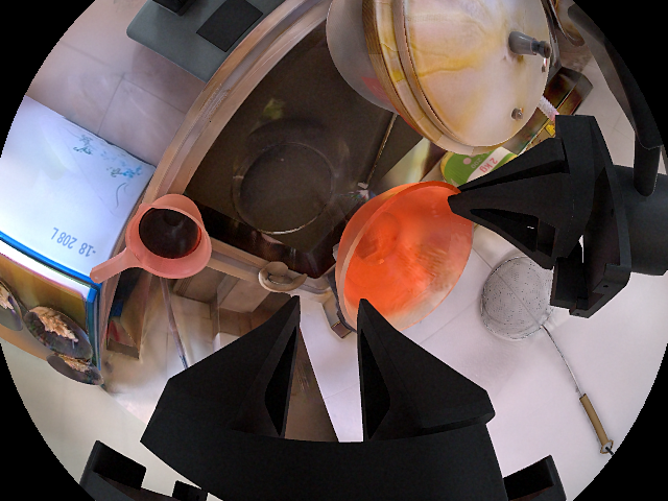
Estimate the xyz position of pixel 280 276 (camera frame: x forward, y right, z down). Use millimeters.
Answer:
(574, -132, 63)

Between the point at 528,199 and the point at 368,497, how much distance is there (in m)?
0.12

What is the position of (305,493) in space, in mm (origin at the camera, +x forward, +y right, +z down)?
(25, -5, 40)

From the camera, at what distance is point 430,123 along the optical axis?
21.1cm

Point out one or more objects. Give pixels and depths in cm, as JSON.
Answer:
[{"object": "pink plastic water ladle", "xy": [199, 259], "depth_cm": 38.2}]

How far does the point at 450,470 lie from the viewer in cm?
2.5

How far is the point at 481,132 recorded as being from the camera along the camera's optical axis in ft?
0.71

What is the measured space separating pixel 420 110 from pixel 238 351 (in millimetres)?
244

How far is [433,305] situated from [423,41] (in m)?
0.22

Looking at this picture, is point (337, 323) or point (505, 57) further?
point (337, 323)

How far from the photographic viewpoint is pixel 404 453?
30 mm

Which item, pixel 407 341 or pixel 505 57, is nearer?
pixel 407 341

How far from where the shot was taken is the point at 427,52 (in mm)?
142

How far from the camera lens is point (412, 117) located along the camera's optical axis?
0.20 metres

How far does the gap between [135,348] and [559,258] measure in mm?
1445

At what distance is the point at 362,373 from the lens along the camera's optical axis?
9.0 centimetres

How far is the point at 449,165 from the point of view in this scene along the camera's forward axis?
0.49 metres

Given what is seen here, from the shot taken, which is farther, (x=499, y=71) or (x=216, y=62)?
(x=216, y=62)
